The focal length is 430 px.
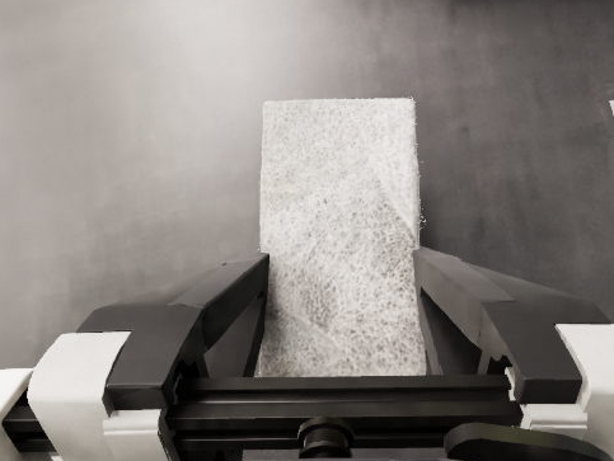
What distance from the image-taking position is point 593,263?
193 mm

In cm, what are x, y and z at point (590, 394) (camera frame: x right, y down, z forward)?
(4.9, 2.8, 7.0)

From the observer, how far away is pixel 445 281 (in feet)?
0.366

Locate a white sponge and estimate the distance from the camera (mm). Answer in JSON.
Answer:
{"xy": [370, 206], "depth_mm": 152}

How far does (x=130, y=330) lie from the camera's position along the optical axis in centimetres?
8.9

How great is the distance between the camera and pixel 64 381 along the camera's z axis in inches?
3.14

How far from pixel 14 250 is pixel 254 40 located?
15.8cm

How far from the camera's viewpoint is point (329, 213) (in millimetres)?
153

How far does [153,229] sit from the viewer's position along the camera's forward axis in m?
0.215

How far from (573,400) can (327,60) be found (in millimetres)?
193

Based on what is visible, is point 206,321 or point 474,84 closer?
point 206,321

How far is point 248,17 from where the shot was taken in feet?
0.745

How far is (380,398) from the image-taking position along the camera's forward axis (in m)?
0.085

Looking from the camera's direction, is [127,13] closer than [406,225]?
No

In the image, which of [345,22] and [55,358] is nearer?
[55,358]

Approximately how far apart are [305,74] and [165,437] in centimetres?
18.5

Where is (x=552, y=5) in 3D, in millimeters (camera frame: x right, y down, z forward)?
(127, -116, 214)

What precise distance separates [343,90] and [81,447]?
0.185m
